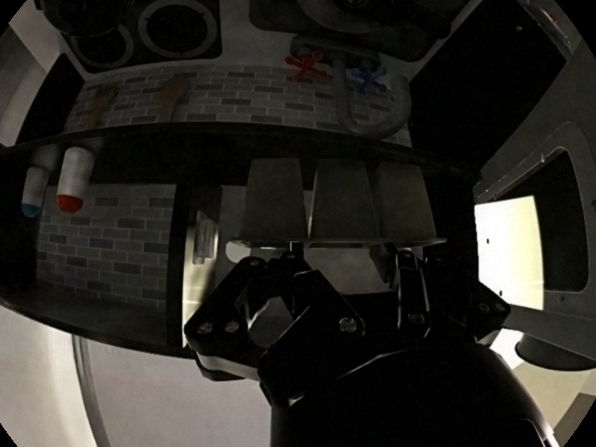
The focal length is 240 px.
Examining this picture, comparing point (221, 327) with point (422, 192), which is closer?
point (221, 327)

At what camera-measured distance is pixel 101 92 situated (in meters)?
0.257

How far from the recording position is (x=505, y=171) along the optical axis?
0.143 meters

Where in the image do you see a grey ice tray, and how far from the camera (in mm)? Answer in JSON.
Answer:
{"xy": [333, 224], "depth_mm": 138}

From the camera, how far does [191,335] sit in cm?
6.9

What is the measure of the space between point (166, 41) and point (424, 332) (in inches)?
16.40

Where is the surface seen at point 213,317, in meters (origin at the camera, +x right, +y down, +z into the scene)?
(-0.030, 0.033, 0.078)

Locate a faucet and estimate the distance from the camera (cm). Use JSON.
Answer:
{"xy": [342, 112], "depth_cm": 25.1}

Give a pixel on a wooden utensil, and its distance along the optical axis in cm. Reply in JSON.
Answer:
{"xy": [181, 80], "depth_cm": 28.6}

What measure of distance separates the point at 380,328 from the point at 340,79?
0.935ft

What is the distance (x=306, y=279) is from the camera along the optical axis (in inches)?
3.73

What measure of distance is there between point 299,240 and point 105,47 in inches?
16.26

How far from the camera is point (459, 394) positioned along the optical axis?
2.7 cm

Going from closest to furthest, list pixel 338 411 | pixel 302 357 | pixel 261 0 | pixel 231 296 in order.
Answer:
1. pixel 338 411
2. pixel 302 357
3. pixel 231 296
4. pixel 261 0

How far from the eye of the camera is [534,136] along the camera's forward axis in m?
0.096

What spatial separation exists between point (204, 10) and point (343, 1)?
0.562 feet

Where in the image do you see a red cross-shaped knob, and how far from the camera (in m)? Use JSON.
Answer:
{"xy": [309, 62], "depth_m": 0.254}

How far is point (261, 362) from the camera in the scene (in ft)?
0.218

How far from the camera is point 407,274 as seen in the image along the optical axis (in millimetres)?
98

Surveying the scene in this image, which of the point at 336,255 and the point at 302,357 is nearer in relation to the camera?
the point at 302,357

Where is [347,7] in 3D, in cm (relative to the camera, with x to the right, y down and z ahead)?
(5.6, -23.5, 18.3)
